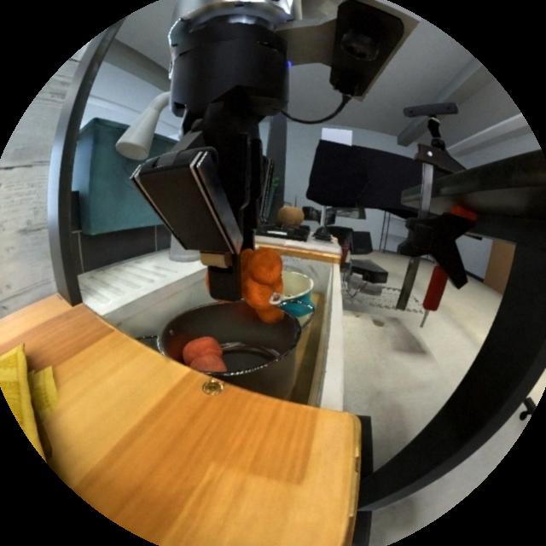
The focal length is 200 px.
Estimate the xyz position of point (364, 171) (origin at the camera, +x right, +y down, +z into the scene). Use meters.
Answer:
(0.542, -0.603, 1.018)

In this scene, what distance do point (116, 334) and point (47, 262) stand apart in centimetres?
12.0

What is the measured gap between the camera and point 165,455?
40 millimetres

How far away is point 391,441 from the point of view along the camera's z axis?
1.470 ft

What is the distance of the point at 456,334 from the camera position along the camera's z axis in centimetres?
107.7

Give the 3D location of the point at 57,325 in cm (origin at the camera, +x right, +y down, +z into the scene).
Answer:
(-14.9, 3.6, 8.1)

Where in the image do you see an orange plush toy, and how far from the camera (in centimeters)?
[254,292], 13.7 centimeters

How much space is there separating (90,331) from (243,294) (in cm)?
11.2

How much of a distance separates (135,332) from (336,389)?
15.9 centimetres

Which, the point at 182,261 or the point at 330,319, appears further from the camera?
the point at 182,261

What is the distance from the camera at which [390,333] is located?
1151 millimetres

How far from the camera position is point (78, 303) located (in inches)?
4.38

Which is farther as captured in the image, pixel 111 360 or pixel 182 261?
pixel 182 261

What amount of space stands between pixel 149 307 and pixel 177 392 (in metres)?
0.114

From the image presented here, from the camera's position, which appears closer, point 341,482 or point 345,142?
point 341,482

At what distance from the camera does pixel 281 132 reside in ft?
2.054

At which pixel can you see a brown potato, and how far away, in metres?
[284, 212], 0.569 metres

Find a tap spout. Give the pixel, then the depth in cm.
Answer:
(135,147), 13.3 cm

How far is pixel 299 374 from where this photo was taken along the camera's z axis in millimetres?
191

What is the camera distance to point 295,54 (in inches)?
3.25
